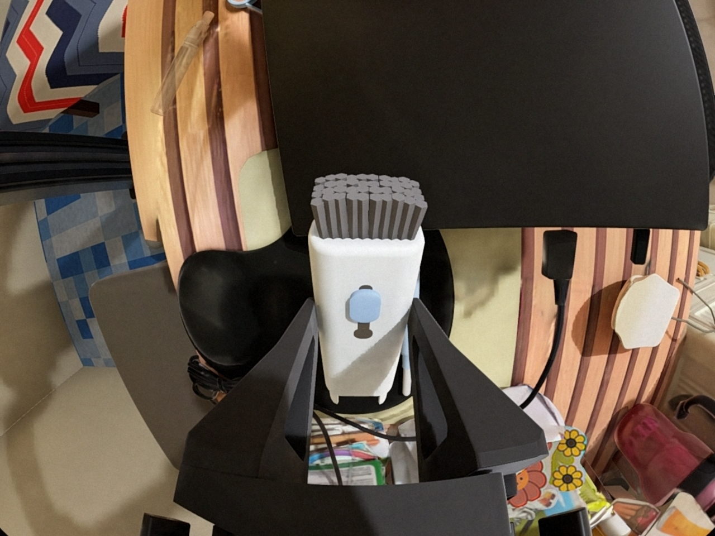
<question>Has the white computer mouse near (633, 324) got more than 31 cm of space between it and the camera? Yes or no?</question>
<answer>no</answer>
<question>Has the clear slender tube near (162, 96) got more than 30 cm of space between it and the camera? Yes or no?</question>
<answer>no</answer>
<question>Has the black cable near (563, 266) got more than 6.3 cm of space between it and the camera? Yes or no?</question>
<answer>yes</answer>
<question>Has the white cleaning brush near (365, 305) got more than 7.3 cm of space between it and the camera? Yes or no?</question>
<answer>yes</answer>
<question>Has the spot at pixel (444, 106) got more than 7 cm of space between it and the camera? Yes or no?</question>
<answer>yes</answer>
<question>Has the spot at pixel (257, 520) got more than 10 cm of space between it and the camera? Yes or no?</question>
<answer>no</answer>
